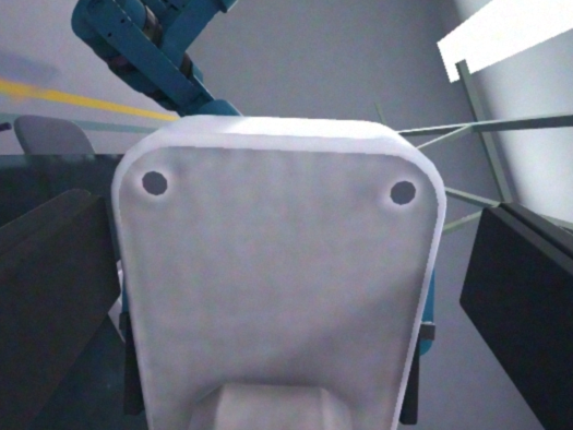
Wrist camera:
1. is the white adapter at x=320, y=213 closer than 40 millimetres to the camera
No.
2. Depth reading at the spot at pixel x=105, y=46 (millimeters)? Just the number.
409
3. Under 91 millimetres from the camera, the spot at pixel x=148, y=145?
Yes.
4. At what distance from the camera does the spot at pixel x=212, y=260 appear (millimeters)? Just the number.
71
5. i need the depth for the spot at pixel x=205, y=132
[millimeters] Just the number.
64
6. Say how far the white adapter at x=320, y=213 is from the spot at pixel x=289, y=281. [millimeters] Just the number.
15
7. How far does the camera sit from the spot at pixel x=407, y=283 (millimeters)? Just the number.
73
8. What's the range from the camera to the spot at pixel x=380, y=257 (millimeters)? Just the number.
71
